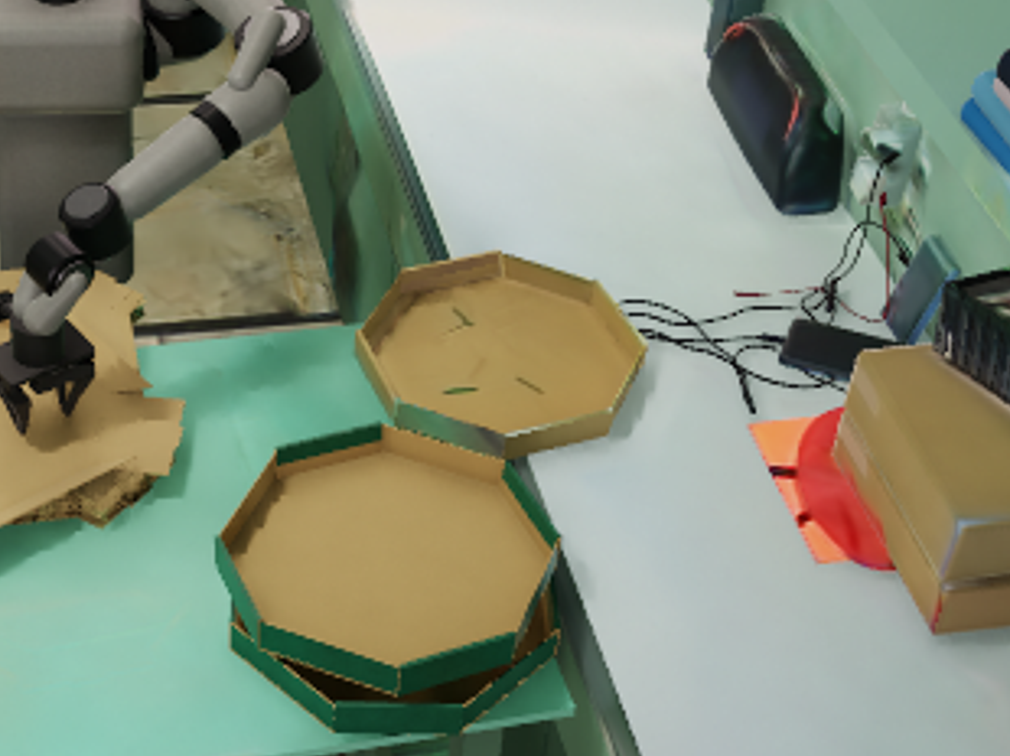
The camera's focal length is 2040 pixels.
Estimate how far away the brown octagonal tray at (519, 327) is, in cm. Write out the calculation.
True size ~ 31.2 cm
Edge pixels: (371, 313), (625, 394)
Size in pixels = sqrt((625 - 371)**2 + (394 - 313)**2) = 267 px
Distance from the camera = focal length * true size / size in pixels = 2040 * 31.2 / 267 = 238.4 cm
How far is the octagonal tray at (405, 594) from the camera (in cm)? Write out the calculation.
True size ~ 32.6 cm
Edge pixels: (238, 507), (537, 607)
Size in pixels = sqrt((537 - 238)**2 + (607 - 507)**2) = 315 px
Distance from the camera = focal length * true size / size in pixels = 2040 * 32.6 / 315 = 211.1 cm
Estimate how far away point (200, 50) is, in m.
2.43
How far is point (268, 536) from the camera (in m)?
2.06
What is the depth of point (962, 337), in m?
2.15
